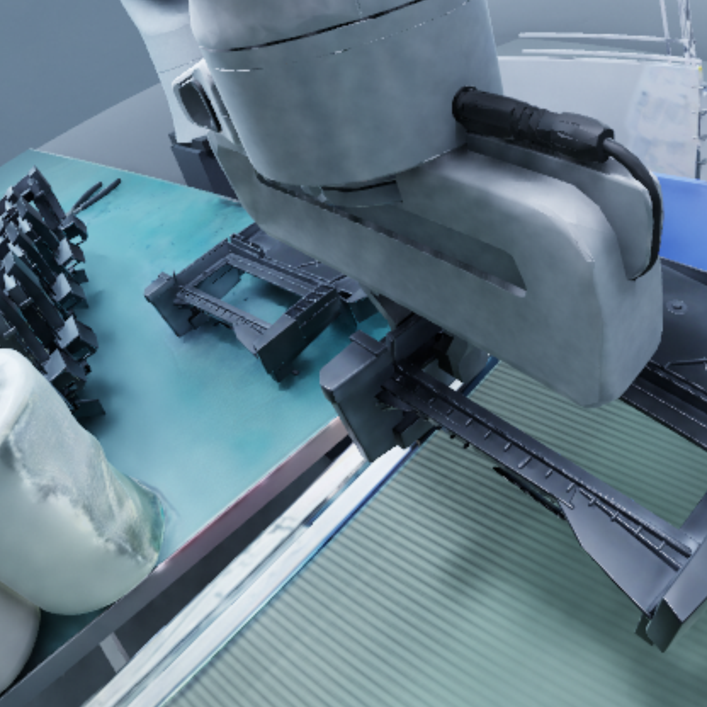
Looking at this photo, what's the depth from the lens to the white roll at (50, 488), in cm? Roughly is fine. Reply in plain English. 30 cm or so.
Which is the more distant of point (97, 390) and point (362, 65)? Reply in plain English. Point (97, 390) is the farther one.
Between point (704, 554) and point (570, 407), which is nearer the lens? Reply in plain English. Point (704, 554) is nearer the lens.
